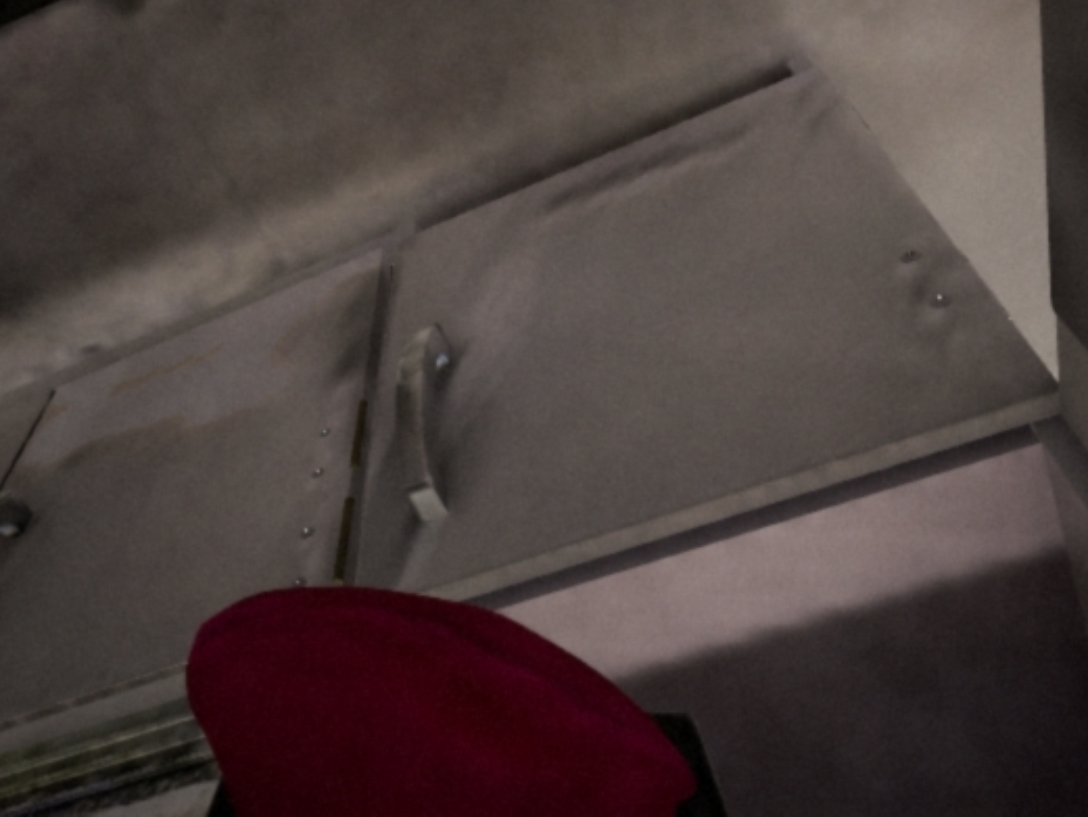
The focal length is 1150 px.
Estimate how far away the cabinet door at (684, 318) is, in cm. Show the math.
Actual size ≈ 25.1 cm
Opposite edges: (376, 415), (949, 236)
Apparent size = √((949 − 376)² + (415 − 236)²) = 600 px
Distance from the camera = focal length × actual size ÷ apparent size = 1150 × 25.1 ÷ 600 = 48.1 cm
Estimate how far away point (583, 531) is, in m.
0.40
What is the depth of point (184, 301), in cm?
74.7
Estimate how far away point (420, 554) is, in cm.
43.0
